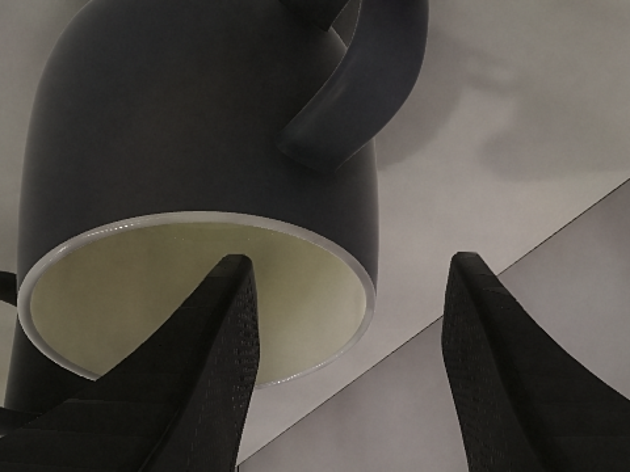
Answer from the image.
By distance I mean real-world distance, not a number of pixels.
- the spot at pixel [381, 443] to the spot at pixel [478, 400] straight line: 26 centimeters
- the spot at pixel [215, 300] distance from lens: 11 centimeters
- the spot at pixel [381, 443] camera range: 34 centimeters
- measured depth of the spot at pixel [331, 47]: 15 centimeters
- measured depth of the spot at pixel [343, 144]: 12 centimeters
